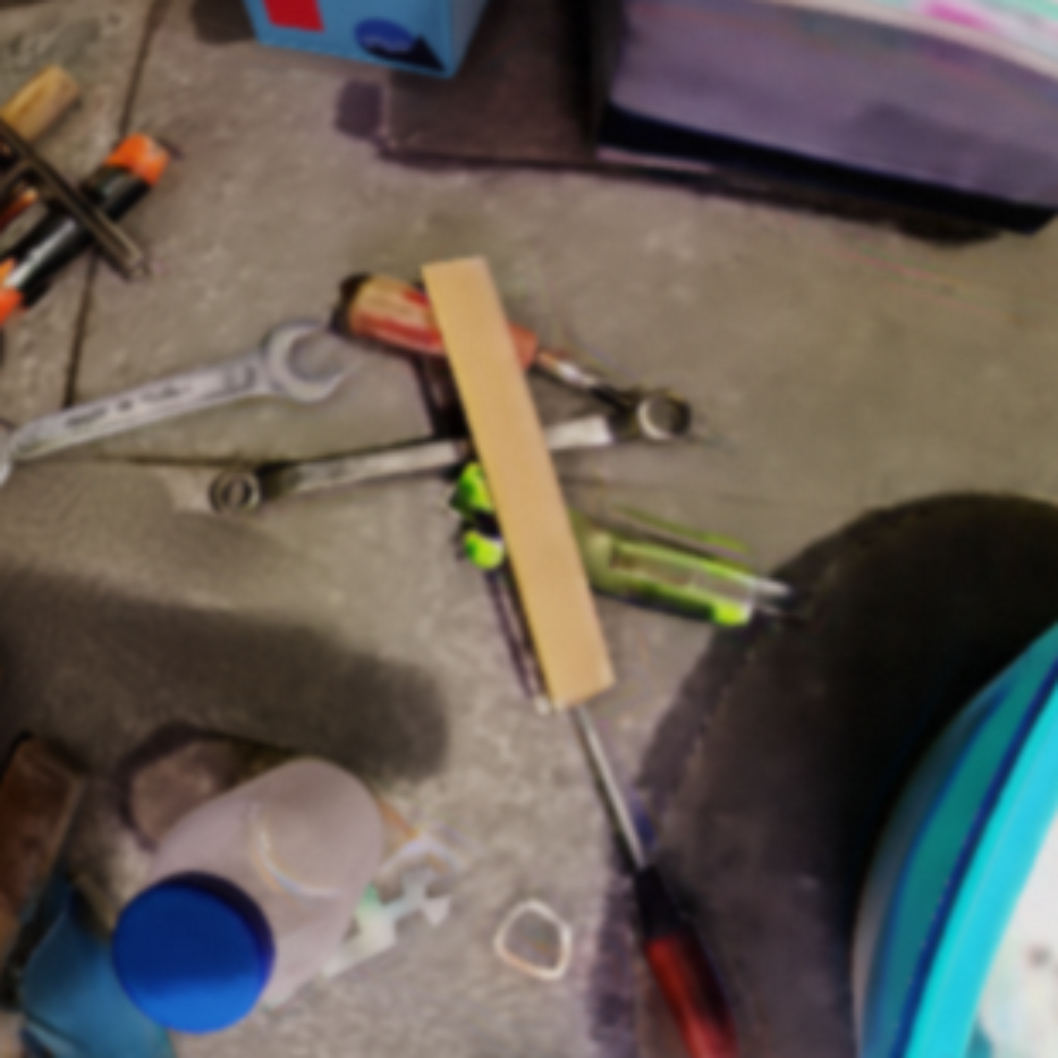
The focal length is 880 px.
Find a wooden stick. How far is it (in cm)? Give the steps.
Pixel: (573, 648)
Edge pixels: (454, 262), (585, 700)
Apparent span = √((585 − 454)² + (700 − 262)²) = 457 px
Physical span ≈ 19.4 cm
Distance from the camera = focal length × physical span / apparent span = 880 × 19.4 / 457 = 37.4 cm
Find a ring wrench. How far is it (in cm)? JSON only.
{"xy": [409, 464], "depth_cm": 37.3}
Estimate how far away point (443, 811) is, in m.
0.376
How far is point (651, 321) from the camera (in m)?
0.384
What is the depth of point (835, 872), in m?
0.365
